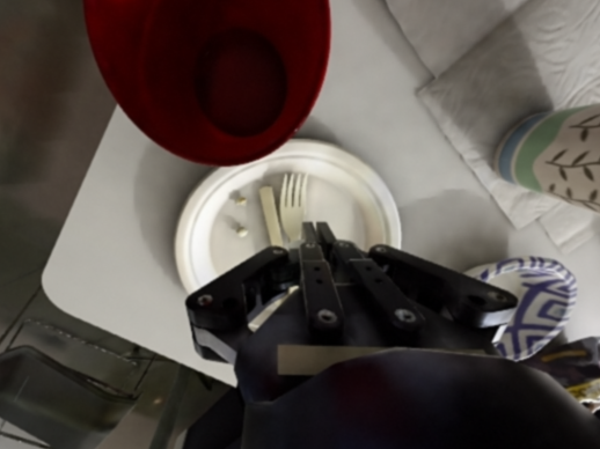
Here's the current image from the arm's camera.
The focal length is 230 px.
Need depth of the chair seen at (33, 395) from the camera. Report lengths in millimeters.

633 mm.

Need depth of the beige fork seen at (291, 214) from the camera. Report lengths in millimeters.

220 mm.

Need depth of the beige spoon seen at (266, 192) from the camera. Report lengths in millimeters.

210 mm.

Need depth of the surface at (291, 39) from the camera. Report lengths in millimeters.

130 mm.

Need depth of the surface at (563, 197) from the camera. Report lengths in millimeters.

187 mm.

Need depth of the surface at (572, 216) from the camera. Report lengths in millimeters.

271 mm.

